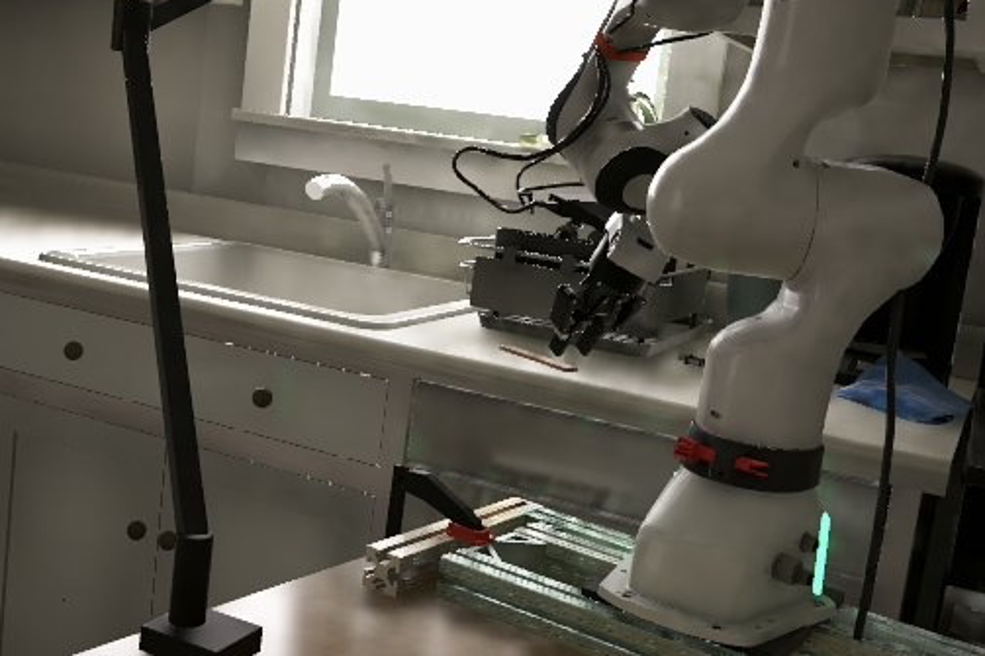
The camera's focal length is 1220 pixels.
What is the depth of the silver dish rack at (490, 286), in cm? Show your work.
True size ≈ 7.5 cm
Edge pixels: (515, 315), (523, 264)
Size in pixels = sqrt((523 - 515)^2 + (315 - 264)^2) = 52 px
Depth = focal length * true size / size in pixels = 1220 * 7.5 / 52 = 176.0 cm
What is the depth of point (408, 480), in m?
1.183
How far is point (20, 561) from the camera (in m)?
1.984
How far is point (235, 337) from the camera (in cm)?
175.4
